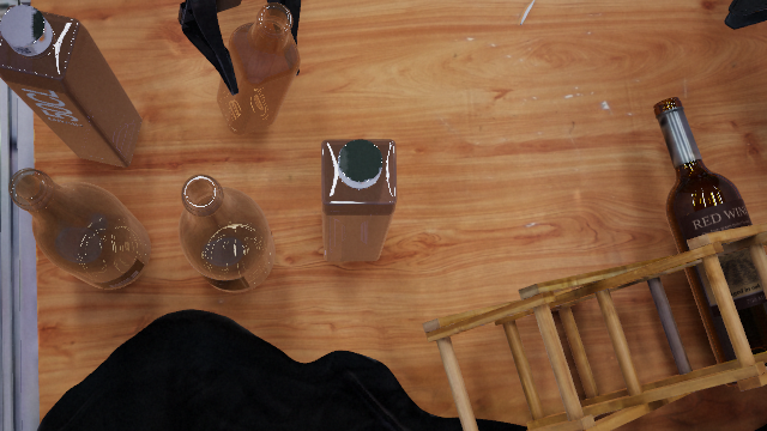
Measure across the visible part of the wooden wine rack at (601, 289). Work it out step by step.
Real span ≈ 13.0 cm
Edges: (593, 271), (636, 417)
Span in pixels = √((636 - 593)² + (417 - 271)²) = 152 px
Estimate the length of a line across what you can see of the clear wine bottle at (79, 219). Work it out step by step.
Real span ≈ 8.0 cm
Edges: (55, 265), (98, 186)
Span in pixels = √((98 - 55)² + (265 - 186)²) = 90 px
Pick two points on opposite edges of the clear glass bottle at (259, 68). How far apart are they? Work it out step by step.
Real span ≈ 5.6 cm
Edges: (232, 63), (294, 76)
Span in pixels = √((294 - 232)² + (76 - 63)²) = 63 px
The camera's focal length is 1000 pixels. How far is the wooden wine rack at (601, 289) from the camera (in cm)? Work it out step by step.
Depth = focal length × real span / span in pixels = 1000 × 13.0 / 152 = 85.5 cm
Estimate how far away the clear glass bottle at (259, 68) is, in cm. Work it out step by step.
Depth = focal length × real span / span in pixels = 1000 × 5.6 / 63 = 88.9 cm
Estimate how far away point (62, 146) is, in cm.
106.1
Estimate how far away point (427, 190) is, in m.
1.072
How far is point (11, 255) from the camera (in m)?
1.054
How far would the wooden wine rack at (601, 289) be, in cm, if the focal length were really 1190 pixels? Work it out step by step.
Depth = focal length × real span / span in pixels = 1190 × 13.0 / 152 = 101.8 cm
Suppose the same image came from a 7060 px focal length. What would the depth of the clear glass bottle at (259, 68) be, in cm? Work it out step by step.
Depth = focal length × real span / span in pixels = 7060 × 5.6 / 63 = 627.6 cm
